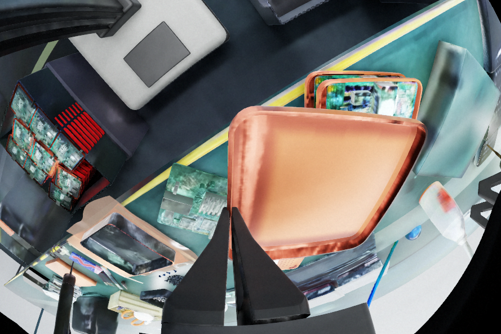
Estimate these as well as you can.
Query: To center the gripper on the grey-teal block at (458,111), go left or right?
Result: Right
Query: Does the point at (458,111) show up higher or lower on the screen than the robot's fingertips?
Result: Higher
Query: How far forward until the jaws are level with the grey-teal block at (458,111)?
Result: Approx. 55 mm
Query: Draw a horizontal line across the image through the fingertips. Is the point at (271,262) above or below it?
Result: Below
